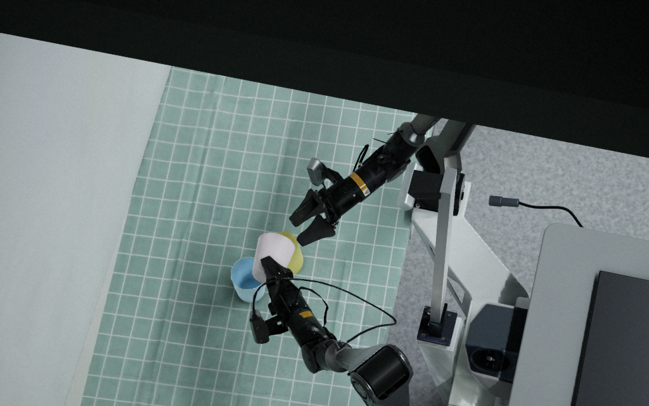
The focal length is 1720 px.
Tell me if the point at (2, 151) is beyond 2 m from the camera. Yes or no? Answer: yes
How far does the pink cup at (274, 247) lie from the point of view of this shot, in m? No need to be exact. Reply in plain English. Answer: About 3.4 m.
Seen from the camera, which is farther off, the point at (192, 75) or the point at (54, 127)? Reply in plain English. Answer: The point at (192, 75) is the farther one.
Where along the depth axis is the point at (174, 394), counting from the camera, in m? No need to be exact. Reply in plain English. Answer: I'd say 3.5 m.
Distance between the point at (174, 394) and the pink cup at (274, 247) please
Use m. No need to be exact. Reply in plain English. Answer: Approximately 0.4 m.
Find the distance between the point at (252, 383) and the camera. Use m. No need to be exact. Reply in plain English. Answer: 3.5 m or so.
Estimate the true distance between the point at (54, 127) and the point at (49, 364). Use m. No need to be exact. Reply in plain English. Answer: Somewhere around 0.5 m.
